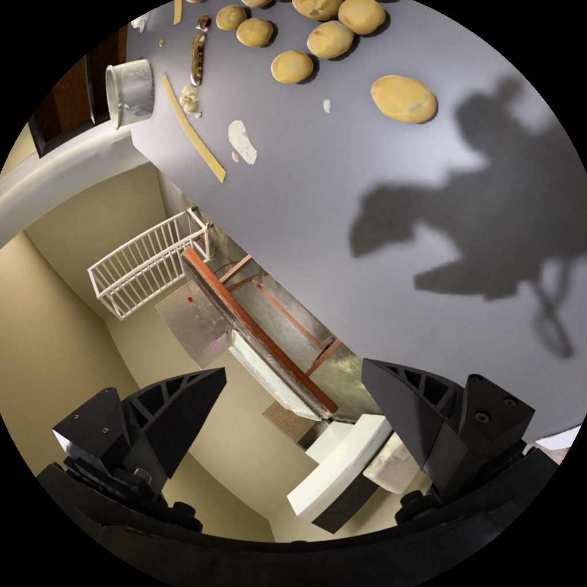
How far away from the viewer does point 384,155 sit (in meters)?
0.132

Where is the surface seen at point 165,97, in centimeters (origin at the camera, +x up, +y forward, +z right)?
(38.2, 24.8, -24.8)

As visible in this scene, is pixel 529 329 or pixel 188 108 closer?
pixel 529 329

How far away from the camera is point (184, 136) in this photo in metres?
0.287

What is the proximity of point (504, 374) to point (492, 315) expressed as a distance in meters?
0.080

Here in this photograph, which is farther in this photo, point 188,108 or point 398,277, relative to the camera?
point 188,108

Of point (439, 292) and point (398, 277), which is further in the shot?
point (398, 277)

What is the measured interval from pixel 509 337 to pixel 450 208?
0.418ft

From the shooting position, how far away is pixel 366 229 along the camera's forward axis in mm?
184

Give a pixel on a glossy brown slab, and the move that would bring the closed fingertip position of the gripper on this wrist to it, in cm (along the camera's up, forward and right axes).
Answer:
(198, 74), offset (34.2, 5.1, -12.9)

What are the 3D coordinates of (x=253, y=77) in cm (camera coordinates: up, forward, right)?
(22.6, 14.6, -4.2)

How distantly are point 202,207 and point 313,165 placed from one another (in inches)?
11.54

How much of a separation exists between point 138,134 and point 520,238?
87.5 cm

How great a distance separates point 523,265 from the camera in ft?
0.307

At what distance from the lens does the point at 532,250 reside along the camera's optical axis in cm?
8.3

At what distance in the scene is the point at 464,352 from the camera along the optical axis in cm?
17.0

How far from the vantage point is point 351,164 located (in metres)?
0.155

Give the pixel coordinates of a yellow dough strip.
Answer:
[173, 101]

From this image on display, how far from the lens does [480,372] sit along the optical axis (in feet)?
0.533
